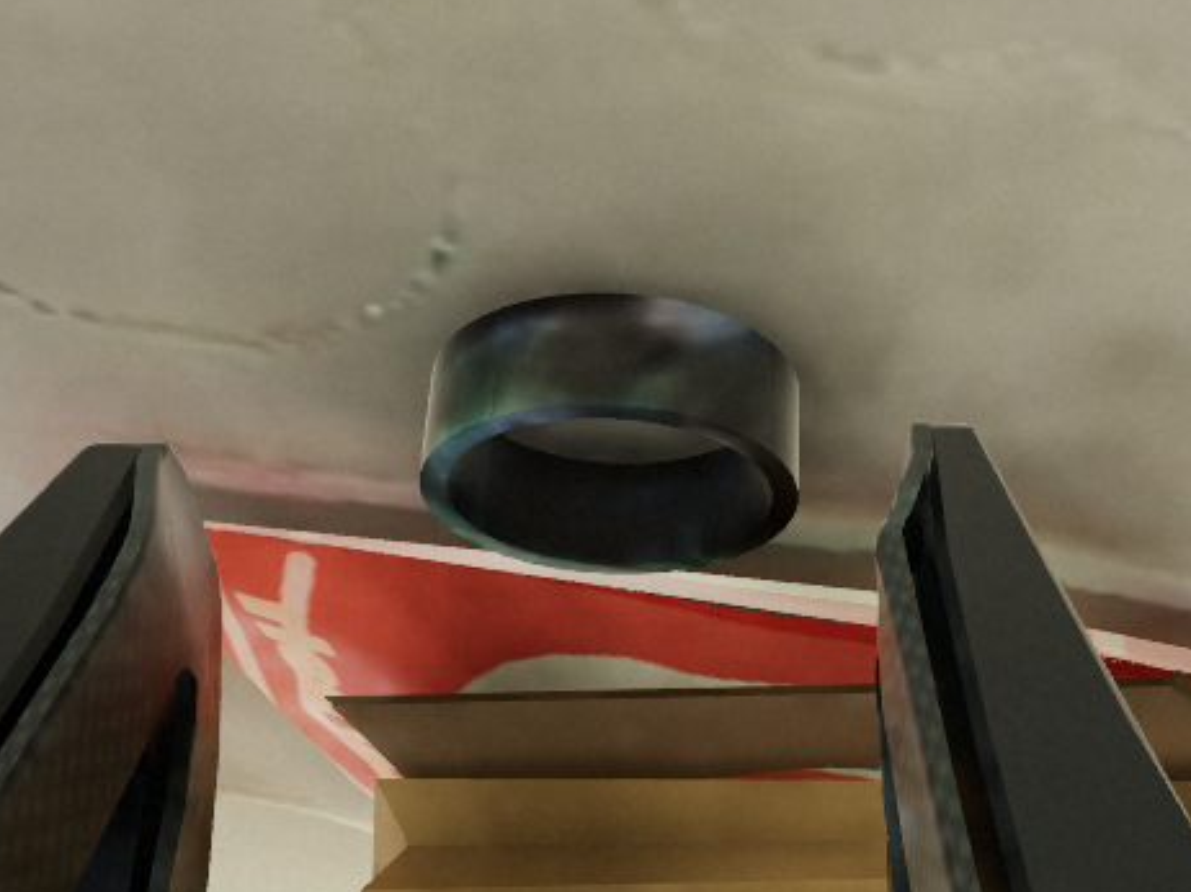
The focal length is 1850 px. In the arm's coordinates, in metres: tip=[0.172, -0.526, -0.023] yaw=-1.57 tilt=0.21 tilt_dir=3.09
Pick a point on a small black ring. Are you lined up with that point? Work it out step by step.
Small black ring: at (596, 524)
Where the gripper would land: (573, 363)
Error right in the picture: about 0.001 m
Error up in the picture: about -0.011 m
Picture right, in the arm's axes = (cos(yaw), sin(yaw)) = (cos(-1.57), sin(-1.57)) = (0.001, -1.000)
Picture up, in the arm's axes = (-sin(yaw), cos(yaw)) = (1.000, 0.001)
Move = error right * picture right + error up * picture up = 0.001 * (0.001, -1.000) + (-0.011) * (1.000, 0.001) = (-0.011, -0.001) m
New position = tip + move = (0.172, -0.526) + (-0.011, -0.001) = (0.161, -0.527) m
Distance to move = sqrt((-0.011)^2 + (-0.001)^2) = 0.011 m
Lined up (within 0.02 m)? 0.011 < 0.02, so yes
